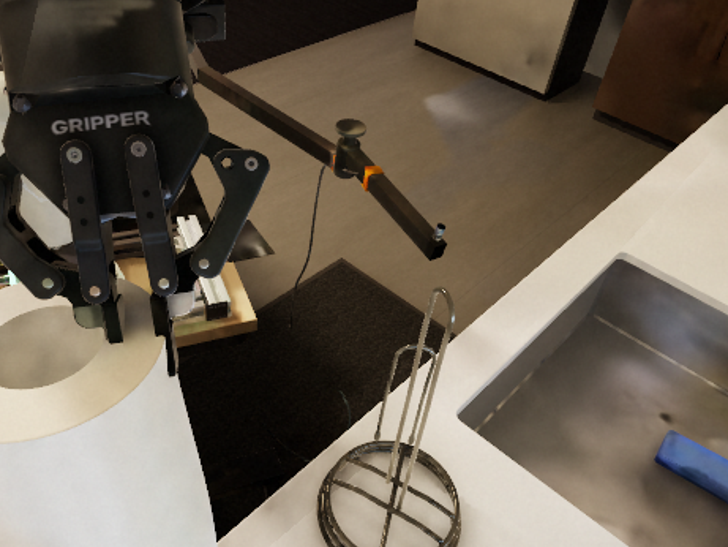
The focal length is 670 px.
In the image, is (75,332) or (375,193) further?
(375,193)

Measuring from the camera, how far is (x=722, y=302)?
1.16 metres

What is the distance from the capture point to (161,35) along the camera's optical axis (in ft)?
0.84

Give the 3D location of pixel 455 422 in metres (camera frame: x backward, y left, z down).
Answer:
(-0.897, -0.120, 0.197)

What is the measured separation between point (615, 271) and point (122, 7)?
117.2 centimetres

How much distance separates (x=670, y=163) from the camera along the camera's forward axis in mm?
1501

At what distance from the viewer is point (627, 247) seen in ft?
4.08

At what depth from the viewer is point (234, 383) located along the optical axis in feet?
6.46

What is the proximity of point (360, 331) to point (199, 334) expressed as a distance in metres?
1.09

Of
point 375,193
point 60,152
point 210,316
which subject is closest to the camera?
point 60,152

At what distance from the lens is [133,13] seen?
0.25m

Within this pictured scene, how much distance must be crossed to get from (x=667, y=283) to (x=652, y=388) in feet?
0.61

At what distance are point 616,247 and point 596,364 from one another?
21.5 cm

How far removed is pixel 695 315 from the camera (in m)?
1.21

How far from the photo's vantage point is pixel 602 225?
128.9 centimetres

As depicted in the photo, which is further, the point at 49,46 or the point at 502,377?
the point at 502,377

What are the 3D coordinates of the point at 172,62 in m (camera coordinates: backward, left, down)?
(-0.263, 0.076, -0.084)

